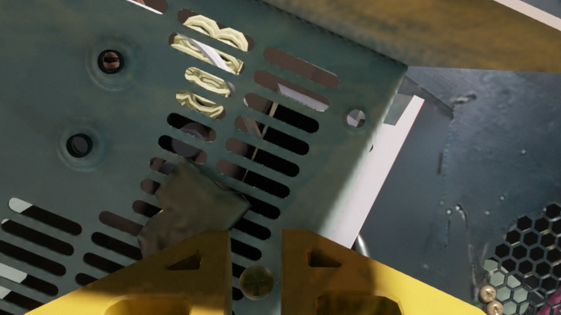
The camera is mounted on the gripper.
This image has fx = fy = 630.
Q: From the tips of the fingers, how far is it to the slotted metal cover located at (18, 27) in mm?
A: 67 mm
